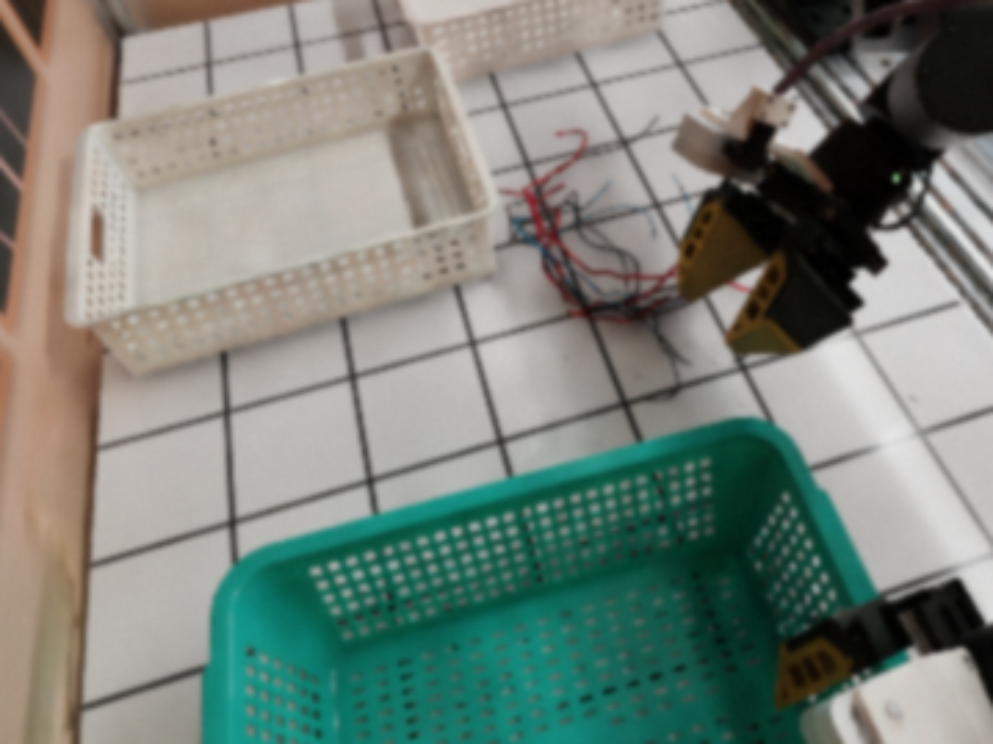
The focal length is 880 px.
the green basket at pixel x=275, y=623 / the large white basket at pixel x=413, y=233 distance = 12 inches
width of the large white basket at pixel x=413, y=233 = 13 inches
the green basket at pixel x=275, y=623 vs the large white basket at pixel x=413, y=233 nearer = the green basket
